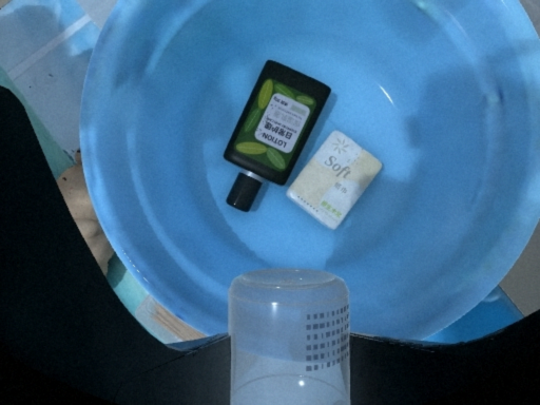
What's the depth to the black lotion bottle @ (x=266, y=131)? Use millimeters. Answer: 236 mm
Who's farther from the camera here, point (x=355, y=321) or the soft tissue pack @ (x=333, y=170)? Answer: the soft tissue pack @ (x=333, y=170)
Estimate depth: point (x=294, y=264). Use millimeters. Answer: 246 mm
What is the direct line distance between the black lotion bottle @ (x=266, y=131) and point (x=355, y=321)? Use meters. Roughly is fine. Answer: 0.15 m
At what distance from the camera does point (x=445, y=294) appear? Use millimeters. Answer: 164 mm
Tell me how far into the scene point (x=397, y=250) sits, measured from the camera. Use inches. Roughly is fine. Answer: 9 in
